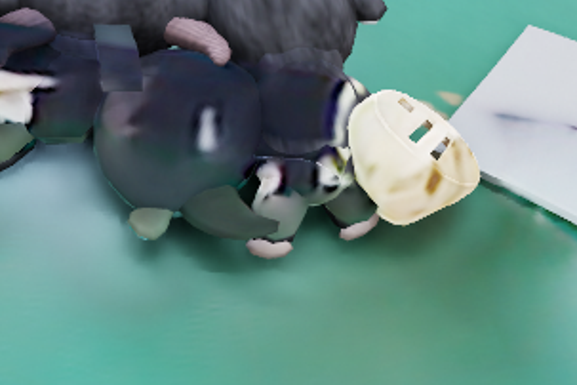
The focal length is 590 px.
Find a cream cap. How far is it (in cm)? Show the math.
Location: (372, 141)
Endpoints: (368, 97), (441, 207)
Apparent size = sqrt((441 - 368)^2 + (207 - 97)^2) = 132 px
Actual size: about 5.0 cm
Depth = focal length * actual size / apparent size = 590 * 5.0 / 132 = 22.3 cm
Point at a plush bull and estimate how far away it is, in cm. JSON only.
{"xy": [298, 75], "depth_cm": 22.3}
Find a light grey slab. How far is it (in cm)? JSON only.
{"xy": [555, 105], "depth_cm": 30.4}
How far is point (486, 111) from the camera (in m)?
0.289
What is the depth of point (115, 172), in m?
0.207
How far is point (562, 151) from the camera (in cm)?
28.1
